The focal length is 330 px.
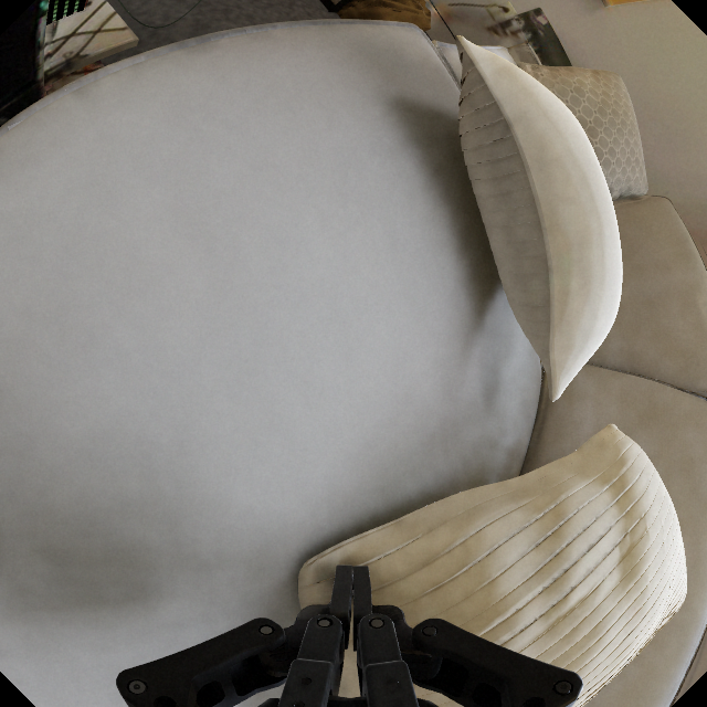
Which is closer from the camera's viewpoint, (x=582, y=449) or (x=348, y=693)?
(x=348, y=693)

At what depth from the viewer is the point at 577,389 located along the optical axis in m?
0.492

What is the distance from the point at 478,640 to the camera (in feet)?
0.222

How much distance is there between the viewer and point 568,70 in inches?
22.34

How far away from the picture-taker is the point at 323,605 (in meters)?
0.099

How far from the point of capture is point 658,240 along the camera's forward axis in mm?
617

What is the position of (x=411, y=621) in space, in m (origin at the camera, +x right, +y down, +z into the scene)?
(0.028, 0.128, 0.118)

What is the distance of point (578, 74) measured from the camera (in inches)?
21.99

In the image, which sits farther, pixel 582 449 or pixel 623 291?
pixel 623 291

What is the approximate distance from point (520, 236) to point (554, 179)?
0.051 metres

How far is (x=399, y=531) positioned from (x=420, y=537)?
11 millimetres

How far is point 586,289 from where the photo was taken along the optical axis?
7.45 inches

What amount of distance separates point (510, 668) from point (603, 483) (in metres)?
0.211

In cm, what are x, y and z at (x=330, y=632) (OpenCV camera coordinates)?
(-0.7, 8.8, 7.7)

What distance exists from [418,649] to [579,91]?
1.173 metres

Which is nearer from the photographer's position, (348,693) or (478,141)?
(348,693)

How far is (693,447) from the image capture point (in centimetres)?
32.5

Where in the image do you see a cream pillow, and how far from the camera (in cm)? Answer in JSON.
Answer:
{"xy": [512, 125], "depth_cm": 15.5}
